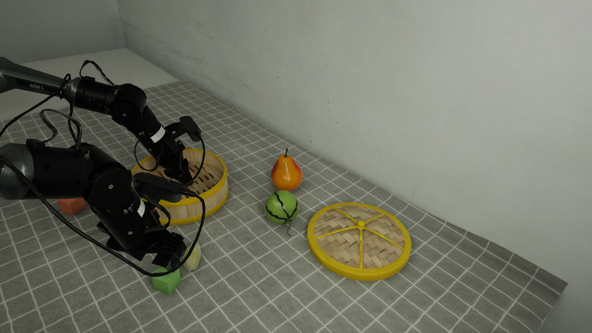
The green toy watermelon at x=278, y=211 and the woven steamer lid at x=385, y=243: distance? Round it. about 23 centimetres
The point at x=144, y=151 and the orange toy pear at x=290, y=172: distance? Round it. about 45 centimetres
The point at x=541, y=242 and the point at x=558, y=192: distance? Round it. about 11 centimetres
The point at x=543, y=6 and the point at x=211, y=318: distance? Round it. about 72 centimetres
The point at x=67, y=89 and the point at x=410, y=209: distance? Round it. about 76 centimetres
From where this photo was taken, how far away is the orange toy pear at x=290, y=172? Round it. about 90 centimetres
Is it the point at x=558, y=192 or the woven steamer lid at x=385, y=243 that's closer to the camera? the point at x=558, y=192
